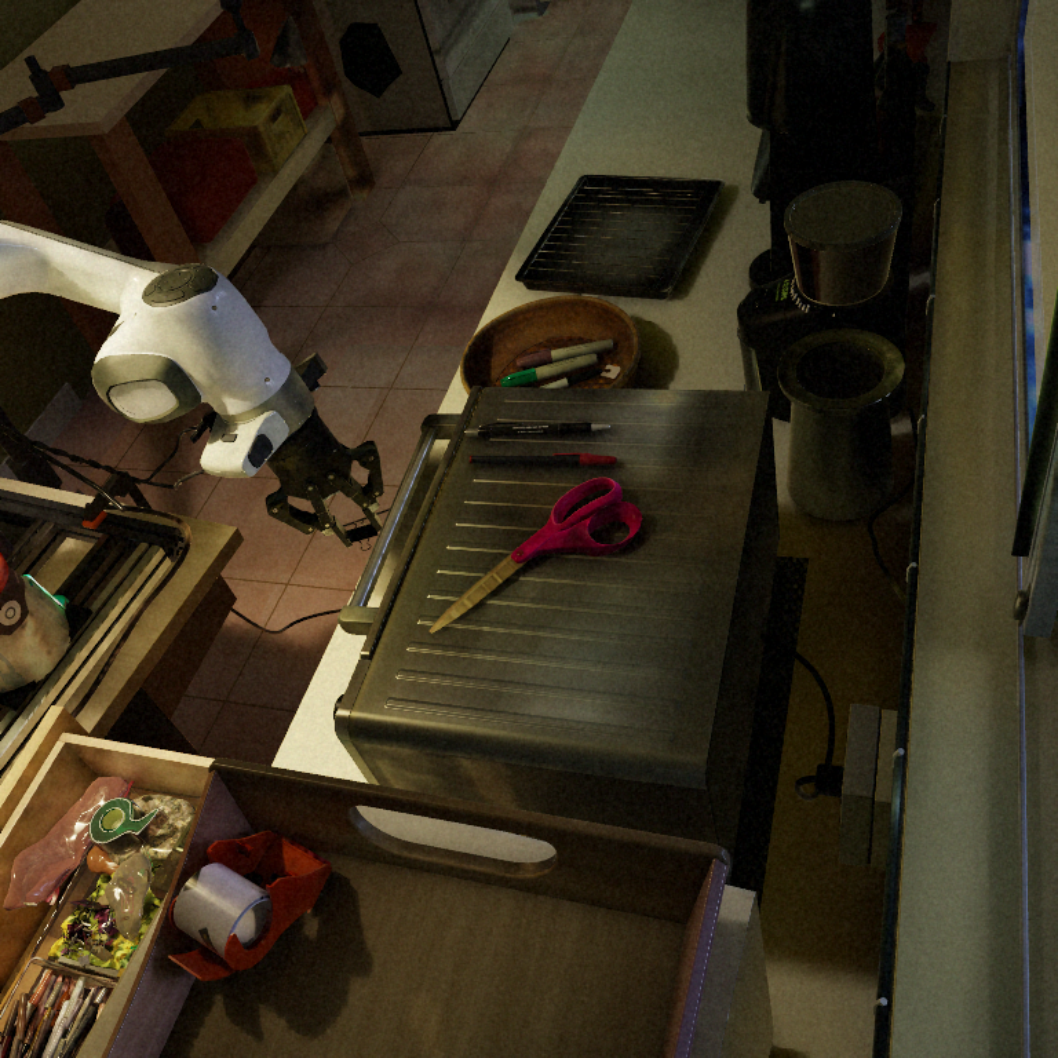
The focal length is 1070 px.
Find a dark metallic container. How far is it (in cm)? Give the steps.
Position in the image: (821, 478)
Edge pixels: (841, 327), (841, 519)
Apparent size = 519 - 327 = 192 px
Physical size ≈ 21.5 cm
Depth = focal length × physical size / apparent size = 1070 × 21.5 / 192 = 119.8 cm
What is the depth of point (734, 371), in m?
1.437
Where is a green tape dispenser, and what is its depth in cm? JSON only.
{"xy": [123, 828], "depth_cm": 130.2}
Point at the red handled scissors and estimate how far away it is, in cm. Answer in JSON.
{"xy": [569, 531], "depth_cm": 94.1}
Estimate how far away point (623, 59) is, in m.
2.108
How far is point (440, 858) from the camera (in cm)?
70.1
